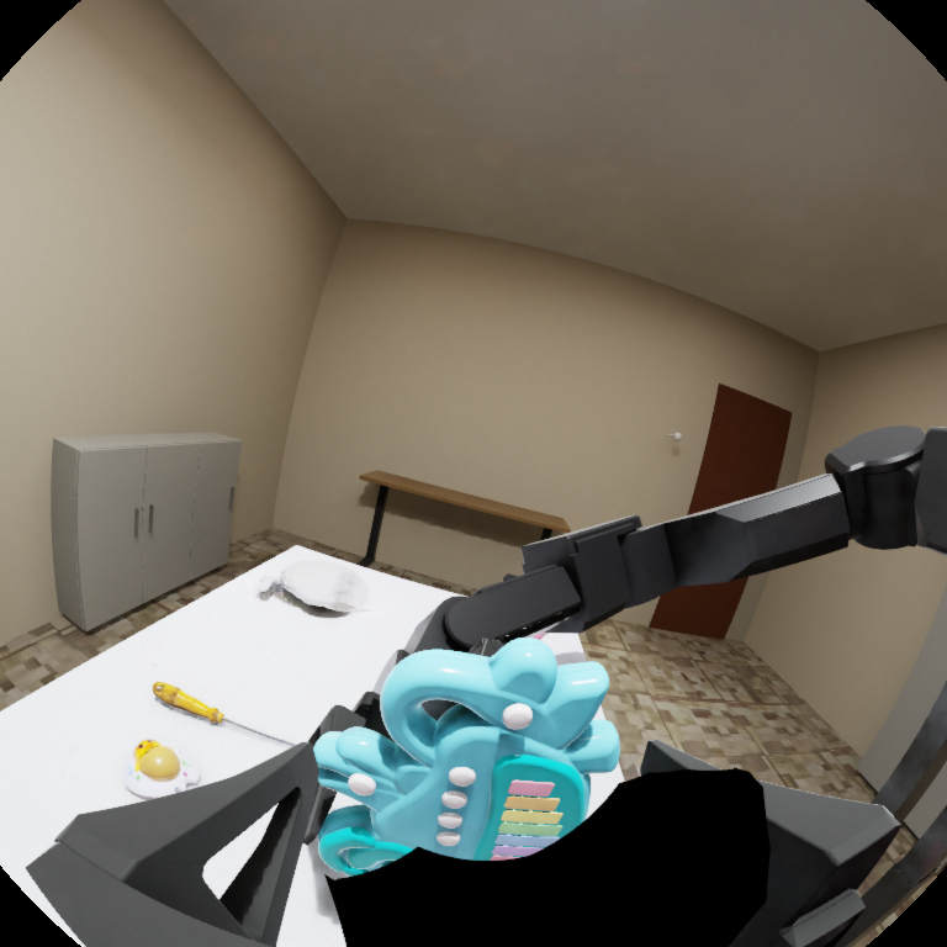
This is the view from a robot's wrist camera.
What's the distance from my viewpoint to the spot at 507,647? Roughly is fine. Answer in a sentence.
I'd estimate 14 cm.
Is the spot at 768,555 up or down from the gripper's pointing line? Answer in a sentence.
Go down.
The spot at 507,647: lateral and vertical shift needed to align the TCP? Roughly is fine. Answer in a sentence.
Slide 1 cm right and 2 cm up.
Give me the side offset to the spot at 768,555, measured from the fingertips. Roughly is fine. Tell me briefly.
32 cm right.
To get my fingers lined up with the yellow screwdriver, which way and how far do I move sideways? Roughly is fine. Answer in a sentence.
That's 29 cm left.
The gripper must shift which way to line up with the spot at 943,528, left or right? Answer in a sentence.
I'd say right.
